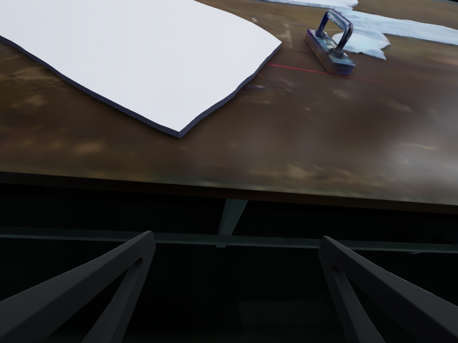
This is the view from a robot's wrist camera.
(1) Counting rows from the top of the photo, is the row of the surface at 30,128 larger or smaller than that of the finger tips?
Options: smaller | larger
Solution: smaller
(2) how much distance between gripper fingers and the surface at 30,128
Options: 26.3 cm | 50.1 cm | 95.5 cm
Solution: 26.3 cm
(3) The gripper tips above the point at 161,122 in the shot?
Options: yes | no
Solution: no
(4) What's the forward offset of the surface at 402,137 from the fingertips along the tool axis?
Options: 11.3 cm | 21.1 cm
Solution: 21.1 cm
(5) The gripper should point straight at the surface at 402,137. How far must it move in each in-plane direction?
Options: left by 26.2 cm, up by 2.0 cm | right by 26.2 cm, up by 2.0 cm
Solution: right by 26.2 cm, up by 2.0 cm
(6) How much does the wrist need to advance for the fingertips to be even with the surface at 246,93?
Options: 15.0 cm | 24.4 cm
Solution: 24.4 cm
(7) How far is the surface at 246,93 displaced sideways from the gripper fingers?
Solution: right by 1.3 cm
